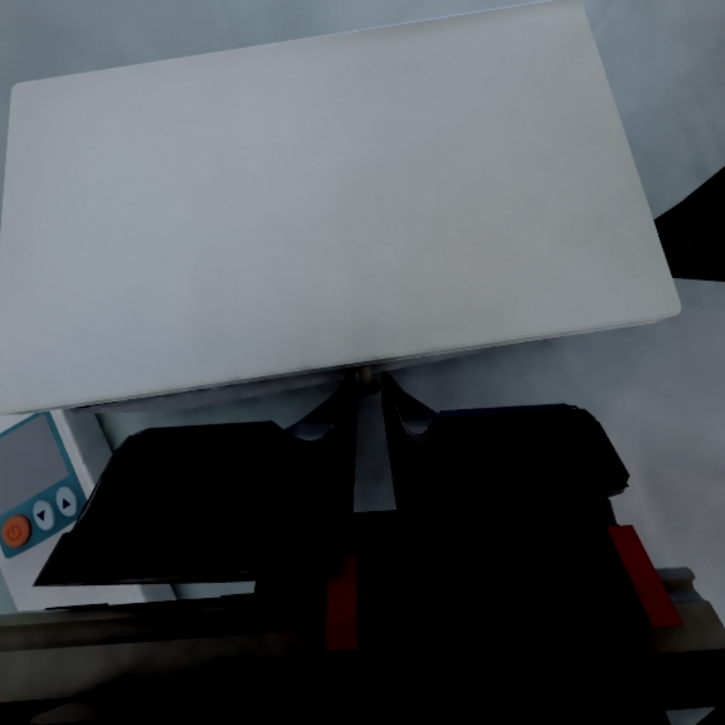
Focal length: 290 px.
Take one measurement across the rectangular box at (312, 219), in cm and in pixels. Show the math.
Actual span ≈ 14.5 cm
Edges: (285, 41), (337, 380)
Span in pixels = √((337 - 285)² + (380 - 41)²) = 343 px
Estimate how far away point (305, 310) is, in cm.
10.3
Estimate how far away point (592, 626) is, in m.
0.03
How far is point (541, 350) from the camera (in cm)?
17.4
